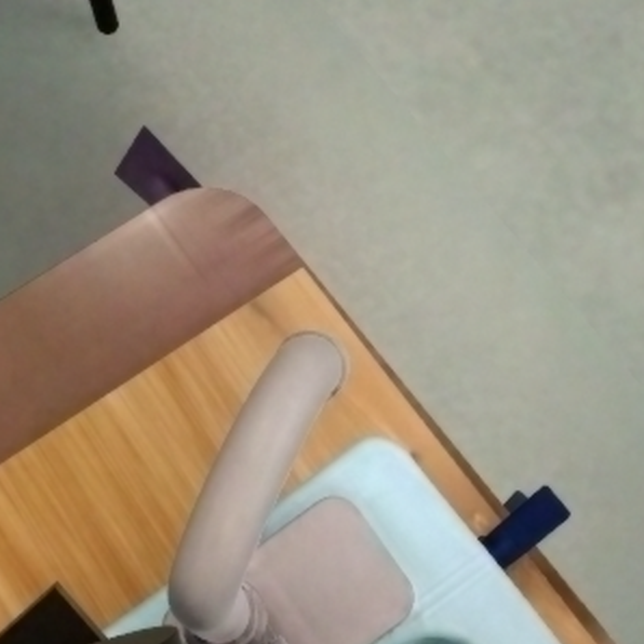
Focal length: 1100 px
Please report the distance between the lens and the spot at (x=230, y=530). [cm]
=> 26.9 centimetres
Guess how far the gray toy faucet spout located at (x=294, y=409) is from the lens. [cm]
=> 27.8 centimetres
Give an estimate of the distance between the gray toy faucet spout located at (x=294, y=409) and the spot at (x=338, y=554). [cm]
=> 14.9 centimetres
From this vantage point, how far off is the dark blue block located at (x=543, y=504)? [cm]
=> 46.9 centimetres
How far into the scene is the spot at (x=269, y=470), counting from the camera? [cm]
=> 27.2 centimetres
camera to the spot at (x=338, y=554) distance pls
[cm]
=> 41.3 centimetres
